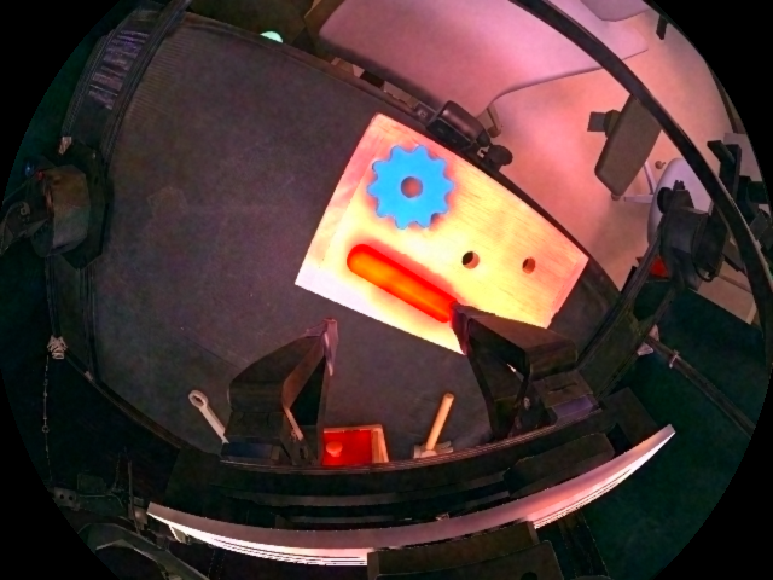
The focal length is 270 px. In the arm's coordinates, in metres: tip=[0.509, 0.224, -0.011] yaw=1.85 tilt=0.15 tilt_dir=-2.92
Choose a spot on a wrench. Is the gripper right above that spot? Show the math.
Wrench: pixel (198, 394)
Spot straight below the gripper: (387, 291)
Offset right in the picture ≈ -0.333 m
Offset up in the picture ≈ -0.206 m
Picture right, in the arm's axes = (cos(yaw), sin(yaw)) = (cos(1.85), sin(1.85)) = (-0.276, 0.961)
Picture up, in the arm's axes = (-sin(yaw), cos(yaw)) = (-0.961, -0.276)
Move = offset right × picture right + offset up × picture up = -0.333 × (-0.276, 0.961) + (-0.206) × (-0.961, -0.276) = (0.290, -0.263) m
Target = tip + move = (0.509, 0.224) + (0.290, -0.263) = (0.799, -0.039) m
Distance to move = √(0.290² + (-0.263)²) = 0.391 m
Lined up (within 0.02 m)? 0.391 ≥ 0.02, so no
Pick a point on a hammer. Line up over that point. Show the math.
Hammer: pixel (416, 453)
Spot straight below the gripper: (387, 291)
Offset right in the picture ≈ 0.031 m
Offset up in the picture ≈ -0.356 m
Picture right, in the arm's axes = (cos(yaw), sin(yaw)) = (cos(1.85), sin(1.85)) = (-0.276, 0.961)
Picture up, in the arm's axes = (-sin(yaw), cos(yaw)) = (-0.961, -0.276)
Move = offset right × picture right + offset up × picture up = 0.031 × (-0.276, 0.961) + (-0.356) × (-0.961, -0.276) = (0.334, 0.128) m
Target = tip + move = (0.509, 0.224) + (0.334, 0.128) = (0.843, 0.352) m
Distance to move = √(0.334² + 0.128²) = 0.358 m
Lined up already (within 0.02 m)? 0.358 ≥ 0.02, so no
